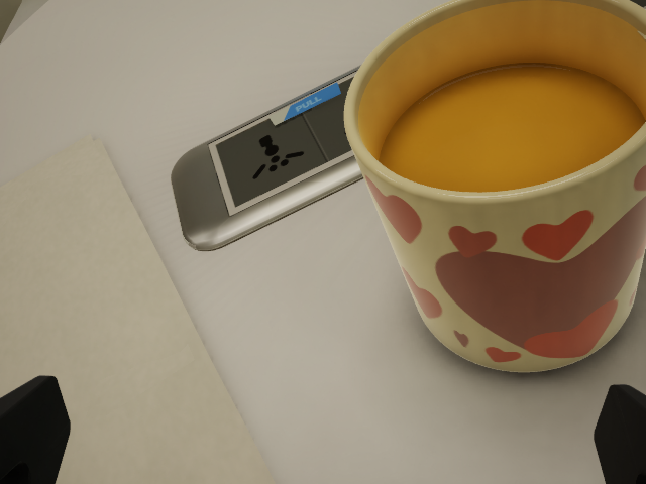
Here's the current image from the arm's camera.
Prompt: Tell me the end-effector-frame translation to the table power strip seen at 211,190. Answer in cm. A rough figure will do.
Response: left: 6 cm, down: 5 cm, forward: 20 cm

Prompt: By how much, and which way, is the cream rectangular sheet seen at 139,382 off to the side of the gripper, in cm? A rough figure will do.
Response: left: 8 cm

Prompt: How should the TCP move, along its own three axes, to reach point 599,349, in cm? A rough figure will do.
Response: right: 9 cm, down: 5 cm, forward: 8 cm

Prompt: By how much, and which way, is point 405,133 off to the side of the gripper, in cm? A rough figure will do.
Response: right: 2 cm

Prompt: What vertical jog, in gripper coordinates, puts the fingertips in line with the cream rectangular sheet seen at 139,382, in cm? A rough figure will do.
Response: down: 10 cm

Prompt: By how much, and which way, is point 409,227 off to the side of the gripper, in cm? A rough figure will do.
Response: right: 2 cm

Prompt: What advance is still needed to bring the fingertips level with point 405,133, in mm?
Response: approximately 101 mm

